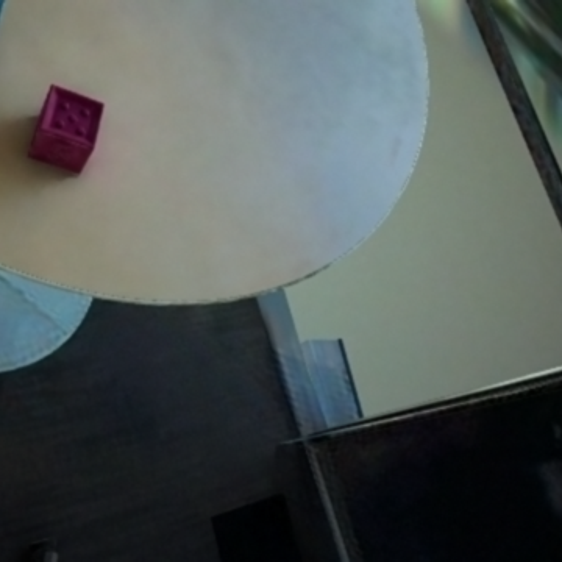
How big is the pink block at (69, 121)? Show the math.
Actual size: about 7.5 cm
Edge pixels: (55, 166), (79, 93)
Apparent size = sqrt((79 - 55)^2 + (166 - 93)^2) = 77 px
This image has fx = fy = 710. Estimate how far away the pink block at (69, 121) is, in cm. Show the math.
Distance = focal length * actual size / apparent size = 710 * 7.5 / 77 = 69.2 cm
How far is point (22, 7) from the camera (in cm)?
74.9
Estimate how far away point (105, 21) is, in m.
0.790
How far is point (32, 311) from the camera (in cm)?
175.4
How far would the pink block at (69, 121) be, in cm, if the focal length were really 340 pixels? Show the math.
Distance = focal length * actual size / apparent size = 340 * 7.5 / 77 = 33.1 cm
